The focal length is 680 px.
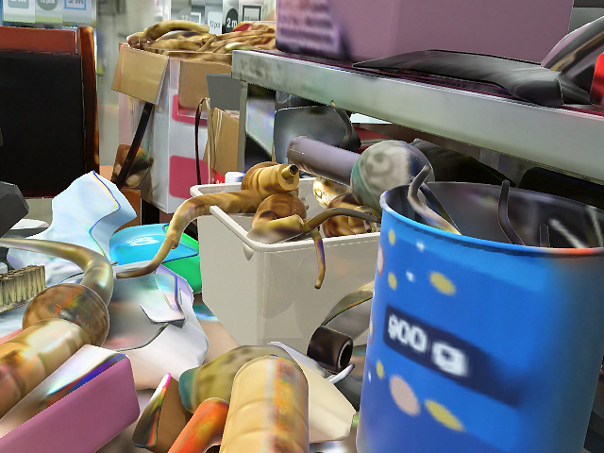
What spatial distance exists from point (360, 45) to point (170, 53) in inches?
34.93

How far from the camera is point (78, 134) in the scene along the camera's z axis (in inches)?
62.44

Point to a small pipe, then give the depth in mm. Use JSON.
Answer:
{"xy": [261, 174], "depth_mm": 630}

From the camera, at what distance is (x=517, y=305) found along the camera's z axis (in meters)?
0.359

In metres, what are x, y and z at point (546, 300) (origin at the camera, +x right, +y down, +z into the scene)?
(0.129, 0.039, 0.358)

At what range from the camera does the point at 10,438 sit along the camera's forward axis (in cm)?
36.0

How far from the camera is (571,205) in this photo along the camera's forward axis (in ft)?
1.508

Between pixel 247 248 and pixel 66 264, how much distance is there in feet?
0.657

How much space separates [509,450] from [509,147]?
23.4 cm

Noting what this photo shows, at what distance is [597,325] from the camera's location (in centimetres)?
37.9

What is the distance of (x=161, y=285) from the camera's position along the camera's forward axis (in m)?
0.583

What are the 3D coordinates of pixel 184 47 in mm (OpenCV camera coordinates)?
(-290, -441, 1682)

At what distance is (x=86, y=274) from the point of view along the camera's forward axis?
1.729ft

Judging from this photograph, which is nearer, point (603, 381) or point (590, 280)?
point (590, 280)

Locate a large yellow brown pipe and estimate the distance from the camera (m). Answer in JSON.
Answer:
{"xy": [85, 307], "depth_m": 0.452}

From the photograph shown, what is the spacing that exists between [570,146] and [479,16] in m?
0.363

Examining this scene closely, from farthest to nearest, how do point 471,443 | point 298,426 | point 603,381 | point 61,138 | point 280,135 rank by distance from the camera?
point 61,138, point 280,135, point 603,381, point 471,443, point 298,426

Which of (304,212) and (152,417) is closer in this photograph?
(152,417)

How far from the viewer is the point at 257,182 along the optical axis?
632mm
